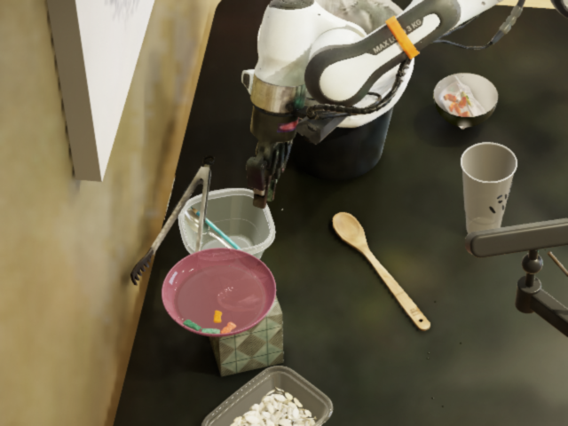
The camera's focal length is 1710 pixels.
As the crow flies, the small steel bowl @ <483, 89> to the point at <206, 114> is 0.53 metres.
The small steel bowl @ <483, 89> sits 3.27 metres from the camera.
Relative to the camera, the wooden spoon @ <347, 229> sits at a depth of 3.08 metres.
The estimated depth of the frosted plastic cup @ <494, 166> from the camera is 3.01 metres.
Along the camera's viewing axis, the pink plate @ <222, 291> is 2.82 metres out.
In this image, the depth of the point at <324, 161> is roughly 3.12 metres.
